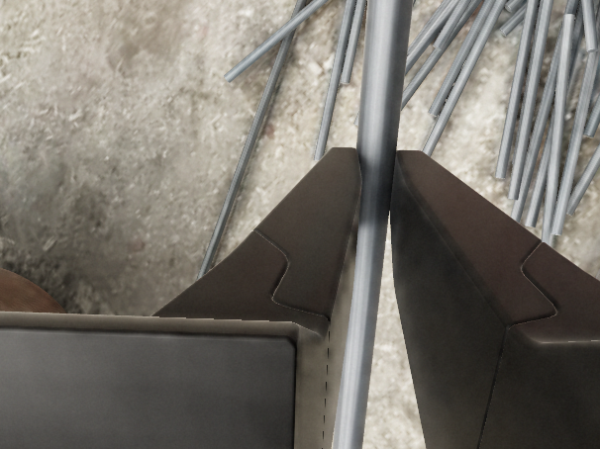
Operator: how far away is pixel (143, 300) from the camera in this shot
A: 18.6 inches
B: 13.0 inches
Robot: A
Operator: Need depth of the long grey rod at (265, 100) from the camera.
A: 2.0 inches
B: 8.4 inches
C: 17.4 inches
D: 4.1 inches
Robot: C
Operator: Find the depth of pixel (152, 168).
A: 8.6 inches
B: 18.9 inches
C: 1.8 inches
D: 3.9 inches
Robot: B
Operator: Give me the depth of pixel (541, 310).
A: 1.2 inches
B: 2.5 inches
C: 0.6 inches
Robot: B
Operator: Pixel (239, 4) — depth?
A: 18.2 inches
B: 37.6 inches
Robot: A
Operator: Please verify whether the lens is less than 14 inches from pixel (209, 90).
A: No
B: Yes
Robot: A
